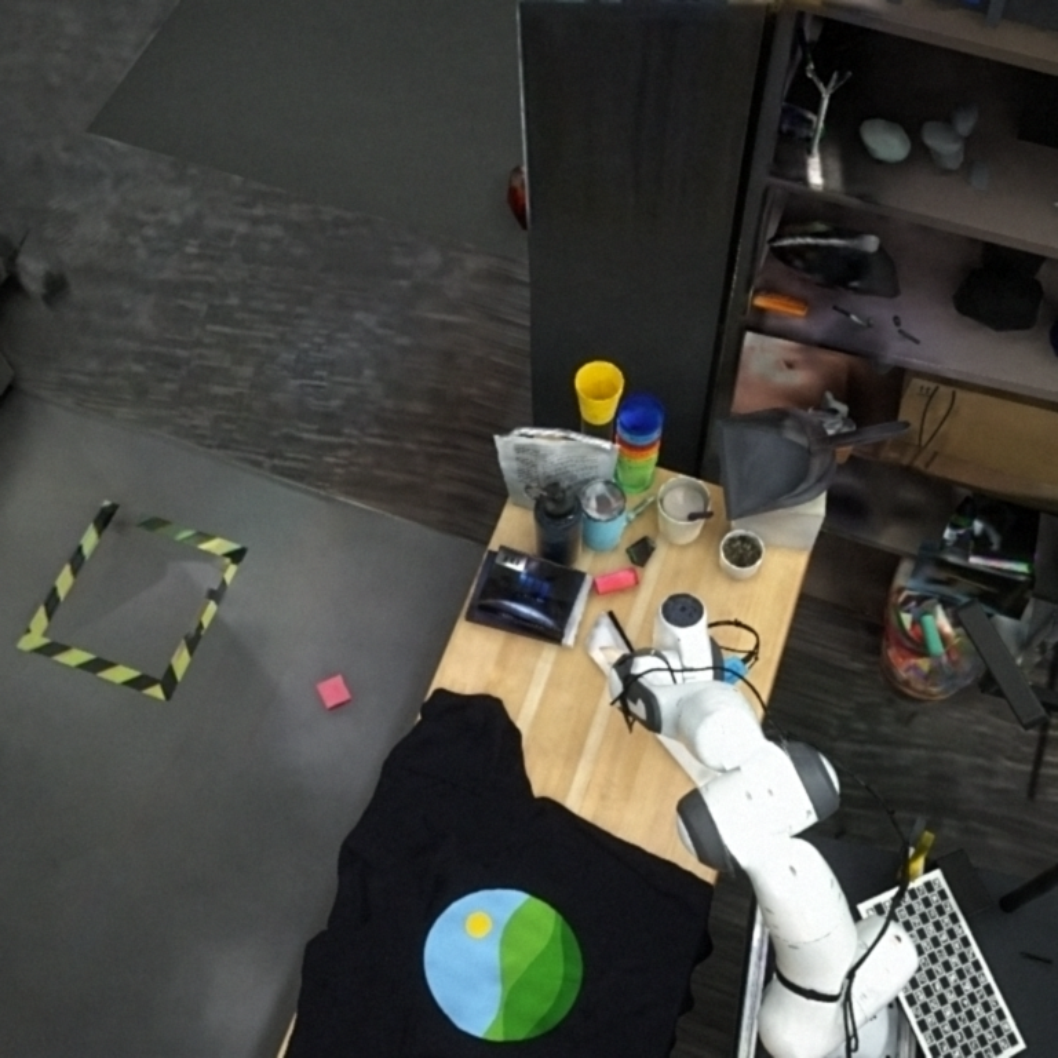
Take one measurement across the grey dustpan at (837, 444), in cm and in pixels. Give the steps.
Actual span ≈ 34.6 cm
Opposite edges: (720, 470), (908, 429)
Span in the image = √((908 - 720)² + (470 - 429)²) = 192 px
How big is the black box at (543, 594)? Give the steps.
Actual span ≈ 17.9 cm
Opposite edges: (487, 576), (577, 605)
Span in the image = √((577 - 487)² + (605 - 576)²) = 95 px
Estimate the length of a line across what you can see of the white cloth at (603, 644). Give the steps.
Actual span ≈ 7.8 cm
Opposite edges: (591, 655), (622, 629)
Span in the image = √((622 - 591)² + (655 - 629)²) = 40 px
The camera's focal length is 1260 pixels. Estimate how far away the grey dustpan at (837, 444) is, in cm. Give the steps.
Depth = focal length · actual span / span in the image = 1260 · 34.6 / 192 = 227.1 cm
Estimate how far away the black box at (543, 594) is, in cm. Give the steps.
Depth = focal length · actual span / span in the image = 1260 · 17.9 / 95 = 237.4 cm
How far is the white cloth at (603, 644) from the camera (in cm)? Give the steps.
Depth = focal length · actual span / span in the image = 1260 · 7.8 / 40 = 245.7 cm
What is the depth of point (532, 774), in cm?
227.8
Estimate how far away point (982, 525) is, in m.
2.93
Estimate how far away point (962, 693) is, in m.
3.38
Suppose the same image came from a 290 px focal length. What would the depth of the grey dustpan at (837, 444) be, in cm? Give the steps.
Depth = focal length · actual span / span in the image = 290 · 34.6 / 192 = 52.3 cm
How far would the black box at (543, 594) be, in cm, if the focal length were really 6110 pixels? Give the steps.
Depth = focal length · actual span / span in the image = 6110 · 17.9 / 95 = 1151.3 cm
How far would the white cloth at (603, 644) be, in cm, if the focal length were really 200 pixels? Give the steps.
Depth = focal length · actual span / span in the image = 200 · 7.8 / 40 = 39.0 cm
